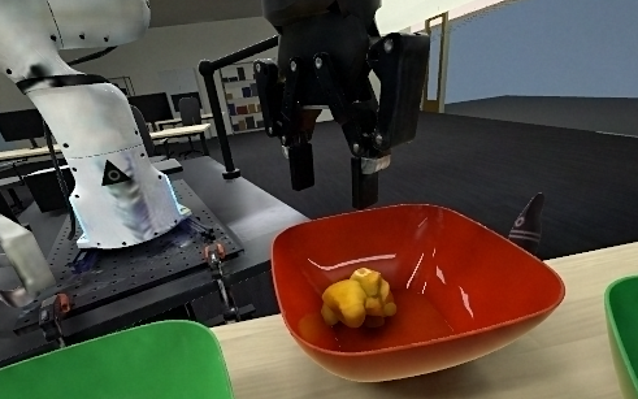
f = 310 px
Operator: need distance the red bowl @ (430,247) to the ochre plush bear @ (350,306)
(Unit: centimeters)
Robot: 13.0 cm
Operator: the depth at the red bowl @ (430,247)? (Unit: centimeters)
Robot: 33.7 cm
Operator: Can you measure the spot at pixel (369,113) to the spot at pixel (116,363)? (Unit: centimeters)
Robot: 23.9 cm
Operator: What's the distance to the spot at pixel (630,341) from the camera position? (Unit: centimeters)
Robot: 19.3 cm
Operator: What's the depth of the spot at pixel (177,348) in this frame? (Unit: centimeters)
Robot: 19.6 cm
